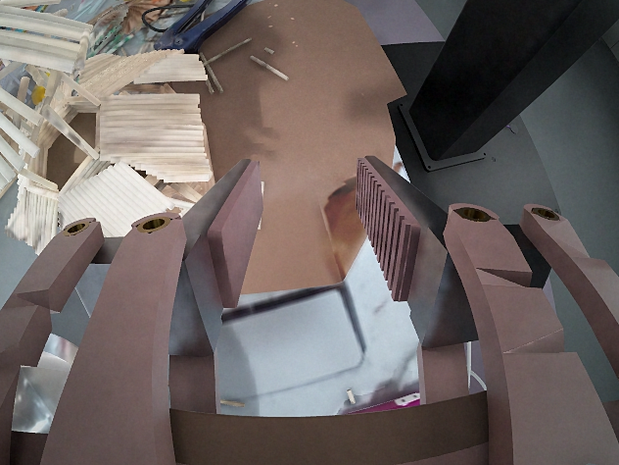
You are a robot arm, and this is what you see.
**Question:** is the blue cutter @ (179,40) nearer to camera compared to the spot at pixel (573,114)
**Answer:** Yes.

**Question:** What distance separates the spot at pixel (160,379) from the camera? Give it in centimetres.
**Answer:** 2.1 cm.

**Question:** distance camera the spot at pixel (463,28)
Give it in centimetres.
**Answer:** 33.0 cm.

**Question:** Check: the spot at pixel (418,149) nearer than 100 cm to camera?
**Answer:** Yes.

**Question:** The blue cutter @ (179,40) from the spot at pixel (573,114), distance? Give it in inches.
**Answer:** 67.7 in.

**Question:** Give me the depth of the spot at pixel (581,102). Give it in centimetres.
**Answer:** 104.3 cm.

